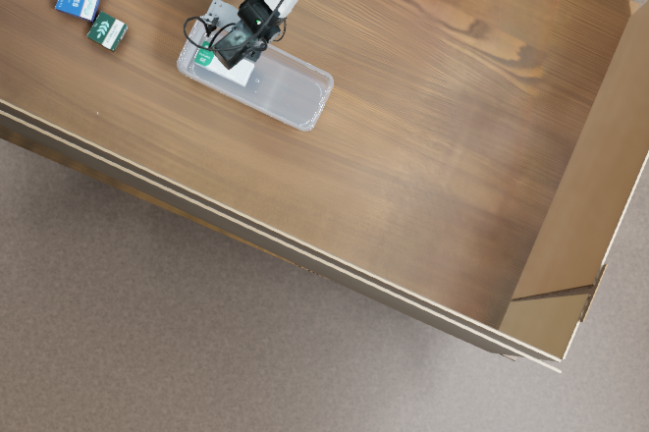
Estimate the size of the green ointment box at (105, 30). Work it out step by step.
Real size ~ 6.8 cm
Edges: (93, 23), (121, 39)
Size in pixels = sqrt((121 - 93)**2 + (39 - 23)**2) = 32 px
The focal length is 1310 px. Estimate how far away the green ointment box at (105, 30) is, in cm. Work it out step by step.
Depth = focal length * real size / size in pixels = 1310 * 6.8 / 32 = 278.4 cm
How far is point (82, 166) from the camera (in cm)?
280.1
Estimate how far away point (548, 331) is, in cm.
230.2
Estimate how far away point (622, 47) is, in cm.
280.6
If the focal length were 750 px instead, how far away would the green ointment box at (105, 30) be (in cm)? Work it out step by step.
Depth = focal length * real size / size in pixels = 750 * 6.8 / 32 = 159.4 cm
